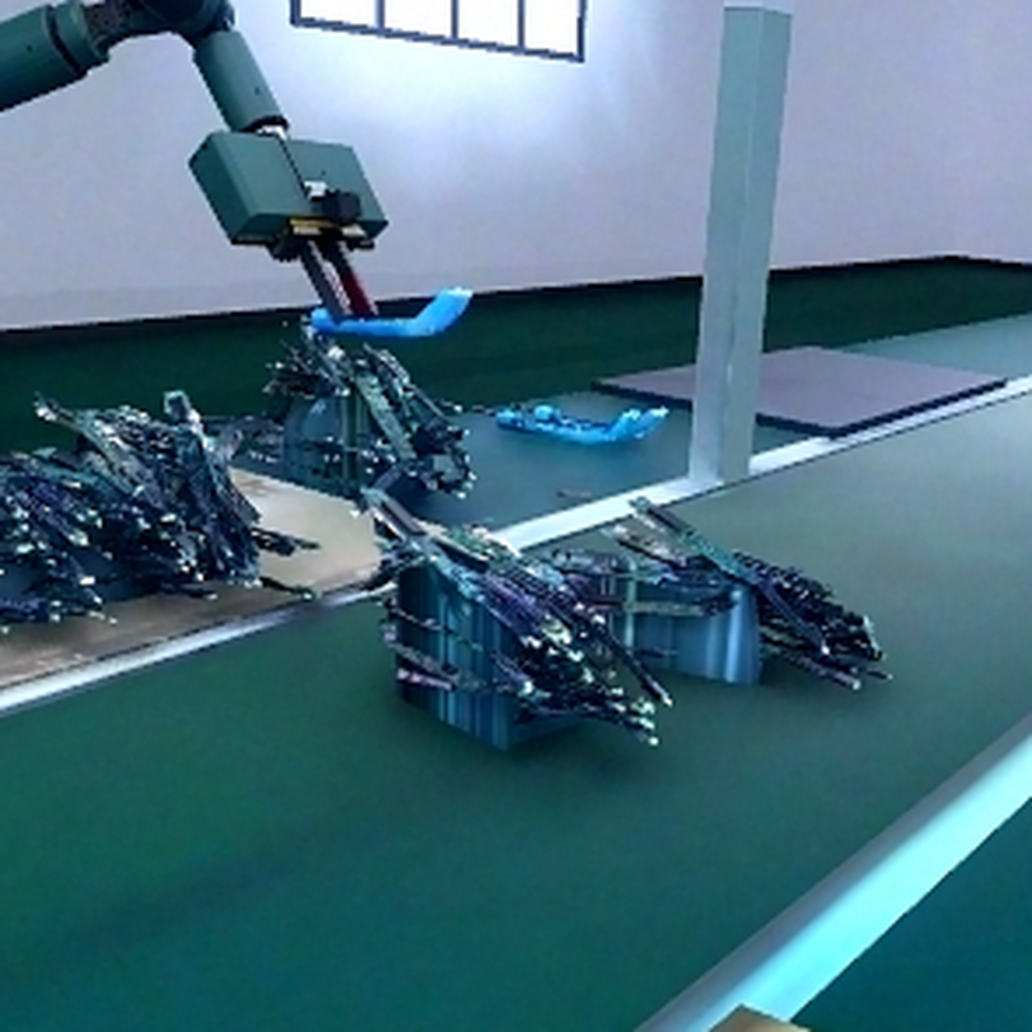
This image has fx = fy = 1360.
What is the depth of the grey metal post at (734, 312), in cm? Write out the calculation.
True span ≈ 39.8 cm
Edge pixels: (721, 486), (758, 10)
Span in pixels = √((758 − 721)² + (486 − 10)²) = 477 px
Distance = focal length × true span ÷ span in pixels = 1360 × 39.8 ÷ 477 = 113.5 cm
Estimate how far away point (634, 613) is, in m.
0.841
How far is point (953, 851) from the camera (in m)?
0.645
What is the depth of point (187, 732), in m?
0.722
